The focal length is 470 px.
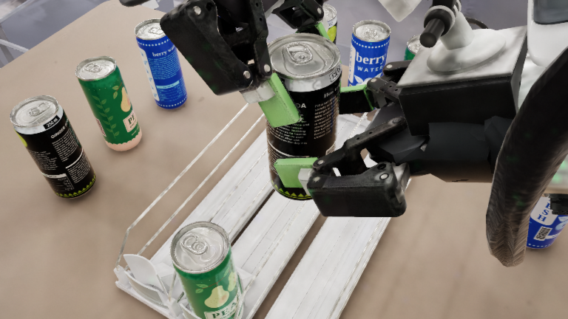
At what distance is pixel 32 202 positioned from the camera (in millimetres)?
620

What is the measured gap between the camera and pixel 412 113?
0.277m

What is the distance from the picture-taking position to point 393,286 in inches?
20.59

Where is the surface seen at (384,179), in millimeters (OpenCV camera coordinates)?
(58, 12, 271)

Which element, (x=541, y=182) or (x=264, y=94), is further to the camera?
(x=264, y=94)

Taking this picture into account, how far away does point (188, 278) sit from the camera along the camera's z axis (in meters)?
0.393

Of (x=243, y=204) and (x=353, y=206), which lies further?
(x=243, y=204)

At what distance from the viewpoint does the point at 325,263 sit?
0.535 meters

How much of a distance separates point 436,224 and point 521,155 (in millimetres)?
440

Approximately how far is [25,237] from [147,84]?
31.3 cm

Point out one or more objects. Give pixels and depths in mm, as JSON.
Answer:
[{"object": "green can", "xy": [209, 275], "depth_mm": 392}, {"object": "white can rack", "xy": [146, 275], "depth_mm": 505}, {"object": "blue water can", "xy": [163, 74], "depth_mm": 684}, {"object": "black soda can", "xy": [32, 128], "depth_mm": 524}]

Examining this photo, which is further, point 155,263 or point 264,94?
point 155,263

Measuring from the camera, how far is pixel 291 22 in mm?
351

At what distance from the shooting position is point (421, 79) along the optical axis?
26.7cm

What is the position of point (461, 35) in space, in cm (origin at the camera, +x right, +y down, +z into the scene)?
(9.6, -6.7, 25.4)

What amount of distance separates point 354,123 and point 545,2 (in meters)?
0.447

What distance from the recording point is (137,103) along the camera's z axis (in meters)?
0.752

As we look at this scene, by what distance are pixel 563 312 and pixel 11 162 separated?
726 millimetres
